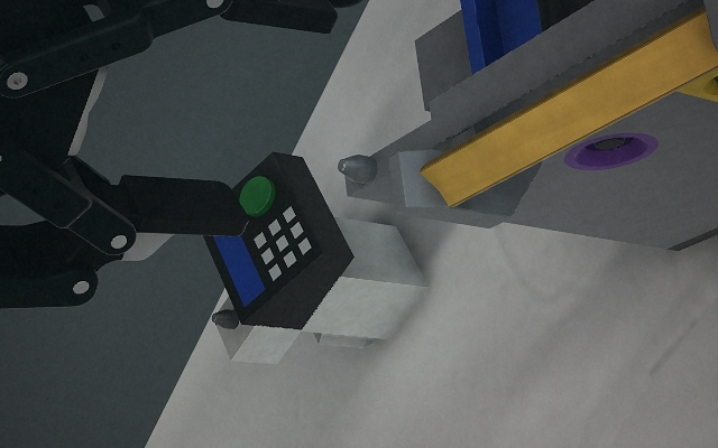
In this picture, how far from the camera is point (503, 261) (mm)? Return JSON.
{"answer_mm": 532}

Quick one: depth of point (24, 48) (mm)? Return JSON.
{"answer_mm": 387}

What depth does the camera see the keypad panel at (344, 300) at (mm)? Return JSON.
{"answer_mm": 547}

Quick one: depth of point (425, 240) (mm)? Return JSON.
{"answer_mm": 567}

What depth would a depth sensor at the camera report for point (703, 128) (mm)? Return JSON.
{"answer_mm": 372}

Camera-to-point (417, 83) range (mm)? Return JSON.
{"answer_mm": 582}

